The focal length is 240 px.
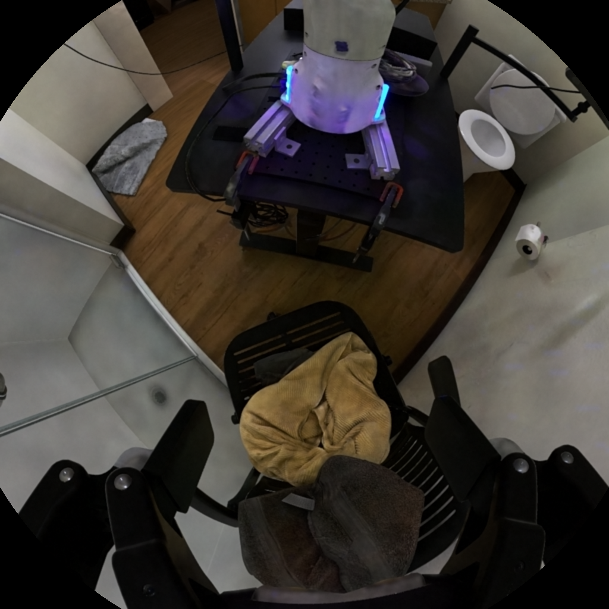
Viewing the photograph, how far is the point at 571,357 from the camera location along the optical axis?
320 mm

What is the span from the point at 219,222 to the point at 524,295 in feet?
4.50

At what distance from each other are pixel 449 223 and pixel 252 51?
26.97 inches

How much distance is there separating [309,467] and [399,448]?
0.23 meters

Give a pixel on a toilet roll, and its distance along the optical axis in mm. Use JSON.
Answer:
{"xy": [533, 235], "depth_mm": 620}

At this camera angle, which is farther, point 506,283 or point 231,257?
point 231,257

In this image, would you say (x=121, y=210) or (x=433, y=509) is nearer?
(x=433, y=509)

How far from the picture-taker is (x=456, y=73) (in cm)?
83.3

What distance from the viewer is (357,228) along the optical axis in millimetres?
1150

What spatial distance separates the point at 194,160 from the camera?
0.39 metres

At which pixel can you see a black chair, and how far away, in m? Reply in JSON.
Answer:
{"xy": [235, 379], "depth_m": 0.622}

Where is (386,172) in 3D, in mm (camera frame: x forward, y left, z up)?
(353, -137, 220)

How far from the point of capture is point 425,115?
1.336ft

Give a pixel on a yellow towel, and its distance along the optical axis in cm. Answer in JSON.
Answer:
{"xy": [300, 405], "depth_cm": 57.2}

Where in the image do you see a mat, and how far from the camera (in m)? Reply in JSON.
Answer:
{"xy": [121, 156], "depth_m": 1.079}

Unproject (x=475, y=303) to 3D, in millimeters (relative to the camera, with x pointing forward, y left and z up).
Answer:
(917, -770, 7)

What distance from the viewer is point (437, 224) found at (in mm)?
394

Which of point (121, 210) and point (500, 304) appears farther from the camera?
point (121, 210)

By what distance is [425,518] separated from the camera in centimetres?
29.3

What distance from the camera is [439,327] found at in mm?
1041

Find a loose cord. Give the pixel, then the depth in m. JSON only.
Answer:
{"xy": [237, 92], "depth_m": 0.322}

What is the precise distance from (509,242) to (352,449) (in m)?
1.26
